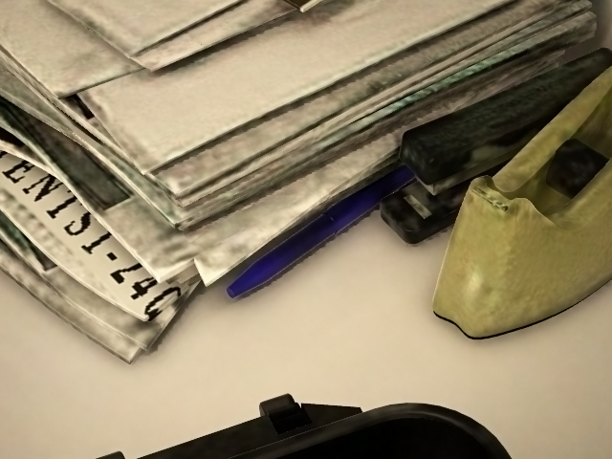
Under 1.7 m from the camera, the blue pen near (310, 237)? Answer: yes
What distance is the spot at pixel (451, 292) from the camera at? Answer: about 0.884 m
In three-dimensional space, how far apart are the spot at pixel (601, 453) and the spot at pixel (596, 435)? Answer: about 0.011 m
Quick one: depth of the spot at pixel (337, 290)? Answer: about 0.911 m
